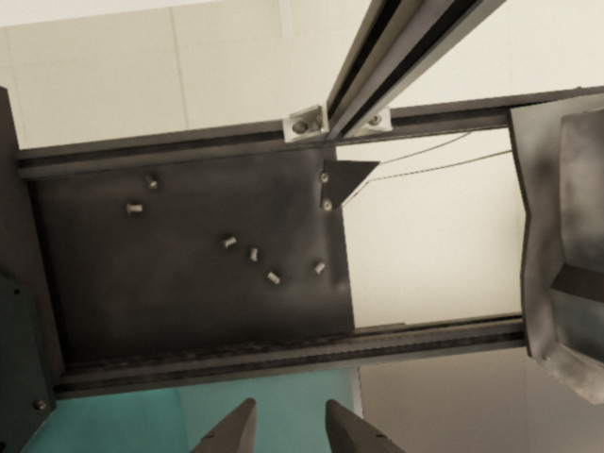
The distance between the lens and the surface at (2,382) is 19.6 cm.
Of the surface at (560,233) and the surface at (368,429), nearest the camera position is the surface at (368,429).
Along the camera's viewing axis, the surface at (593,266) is 21.8 cm out.
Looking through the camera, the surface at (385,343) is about 23.6 cm away.
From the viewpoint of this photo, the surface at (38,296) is 21.2 cm away.
